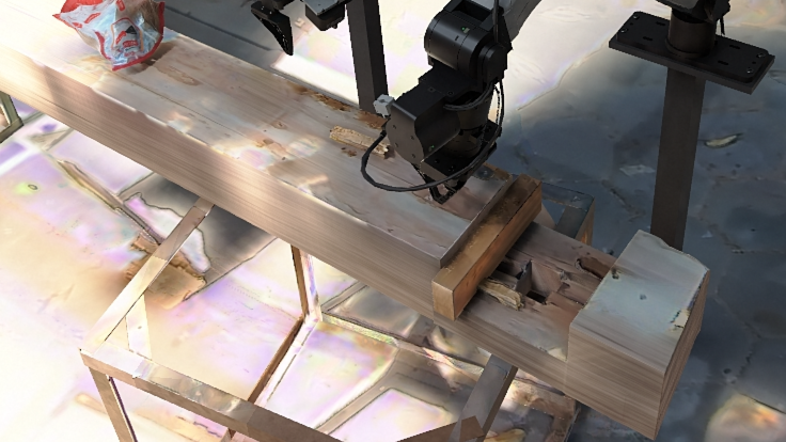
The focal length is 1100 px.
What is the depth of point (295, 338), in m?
2.113
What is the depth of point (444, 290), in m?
1.333
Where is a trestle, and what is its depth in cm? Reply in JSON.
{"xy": [8, 116], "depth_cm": 265.1}
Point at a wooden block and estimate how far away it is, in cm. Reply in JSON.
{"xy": [507, 216], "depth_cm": 140.3}
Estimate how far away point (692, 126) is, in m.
1.637
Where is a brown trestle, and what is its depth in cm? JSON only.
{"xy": [139, 362], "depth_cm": 145.0}
